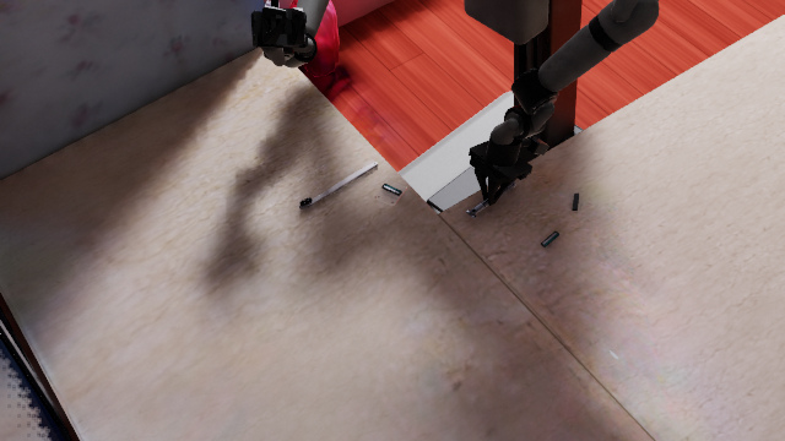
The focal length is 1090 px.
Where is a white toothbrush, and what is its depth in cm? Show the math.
Pixel: (353, 178)
Edge pixels: (299, 206), (377, 164)
Size in the image = sqrt((377 - 299)^2 + (206 - 164)^2) = 89 px
True size ≈ 17.8 cm
Depth = focal length * true size / size in the image = 1090 * 17.8 / 89 = 218.0 cm
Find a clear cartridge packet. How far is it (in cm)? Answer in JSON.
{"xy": [391, 191], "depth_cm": 205.6}
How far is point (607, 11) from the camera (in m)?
1.70
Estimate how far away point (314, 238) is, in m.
2.01
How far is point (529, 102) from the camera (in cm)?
180.7
